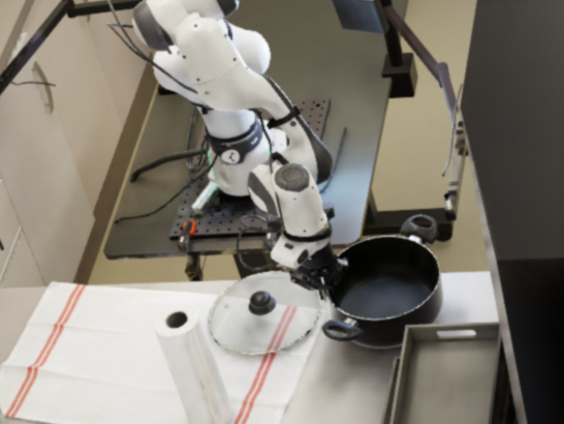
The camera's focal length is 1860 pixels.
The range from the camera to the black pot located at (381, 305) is 393 cm.
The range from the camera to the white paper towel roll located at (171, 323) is 365 cm.
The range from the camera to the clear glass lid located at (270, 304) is 396 cm.
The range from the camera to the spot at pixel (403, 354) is 366 cm.
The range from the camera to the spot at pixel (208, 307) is 405 cm.
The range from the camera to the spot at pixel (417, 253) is 394 cm.
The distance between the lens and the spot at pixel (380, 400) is 374 cm.
